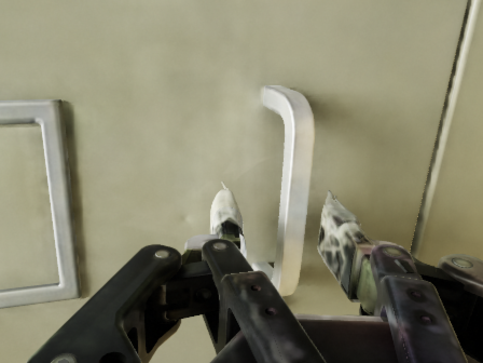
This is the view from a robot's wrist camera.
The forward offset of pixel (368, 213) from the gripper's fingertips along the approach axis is 2.2 centimetres.
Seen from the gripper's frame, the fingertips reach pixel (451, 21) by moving 8.0 centimetres to the right, 7.6 centimetres up and 3.1 centimetres forward.
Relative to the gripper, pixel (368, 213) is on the right.
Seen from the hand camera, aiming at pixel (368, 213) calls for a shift down.
